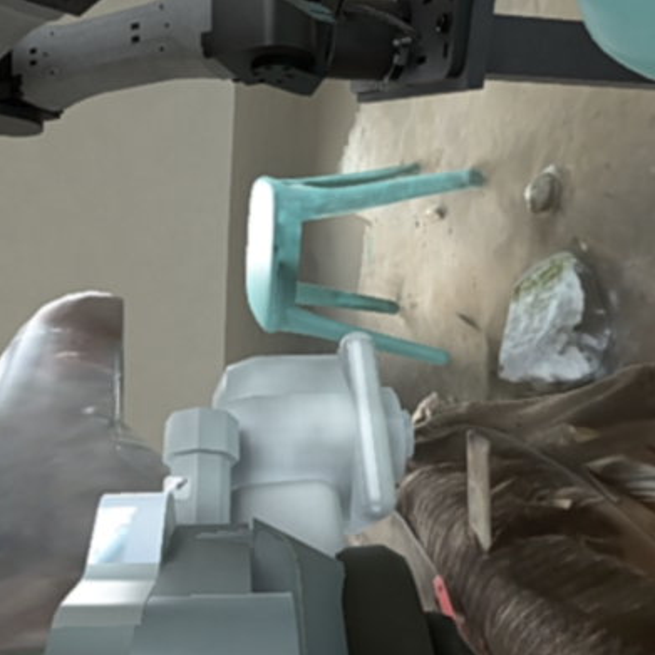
How wide does the white stone block measure?
=> 14.1 cm
Distance from camera: which is greater, the flat grey-beige strip at (478, 496) or the white stone block?
=> the white stone block
How far is it from the white stone block at (540, 335) over to the teal seat at (272, 305)?
=> 50.5 cm
